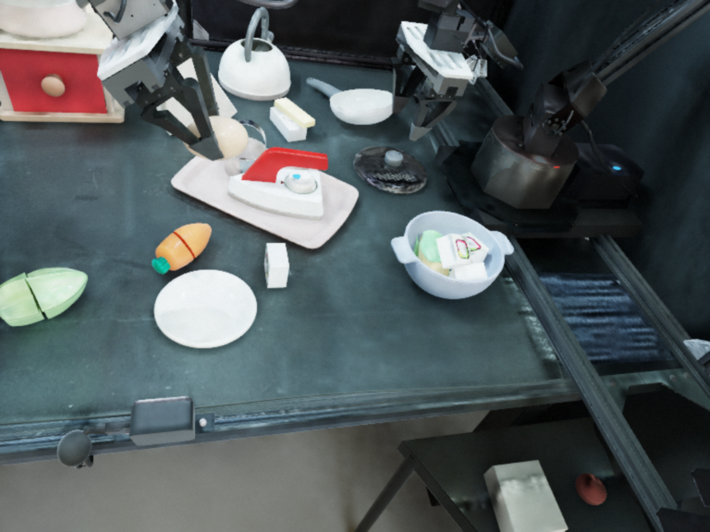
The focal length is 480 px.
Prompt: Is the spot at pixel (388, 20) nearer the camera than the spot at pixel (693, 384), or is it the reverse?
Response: The spot at pixel (693, 384)

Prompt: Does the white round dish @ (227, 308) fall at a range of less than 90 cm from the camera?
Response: Yes

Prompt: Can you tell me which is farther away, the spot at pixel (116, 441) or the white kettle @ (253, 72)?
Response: The white kettle @ (253, 72)

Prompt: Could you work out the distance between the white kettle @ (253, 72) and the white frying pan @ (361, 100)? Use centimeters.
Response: 19.3 cm

